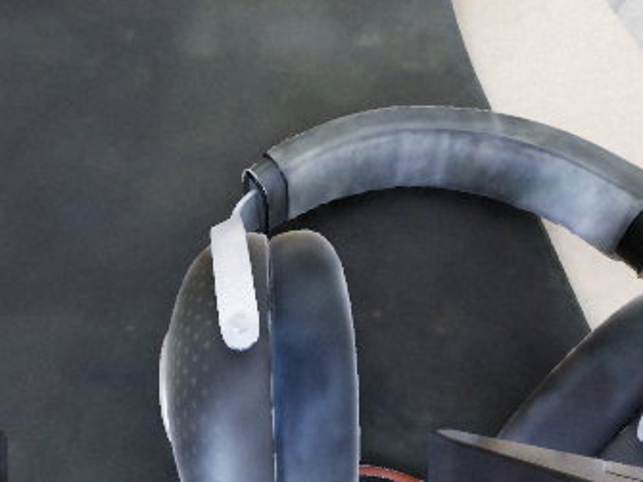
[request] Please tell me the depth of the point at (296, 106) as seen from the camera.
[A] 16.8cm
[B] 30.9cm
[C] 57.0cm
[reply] B
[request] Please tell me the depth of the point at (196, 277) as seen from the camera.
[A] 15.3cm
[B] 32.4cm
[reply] A
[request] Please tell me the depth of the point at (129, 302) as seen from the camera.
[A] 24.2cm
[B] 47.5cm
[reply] A
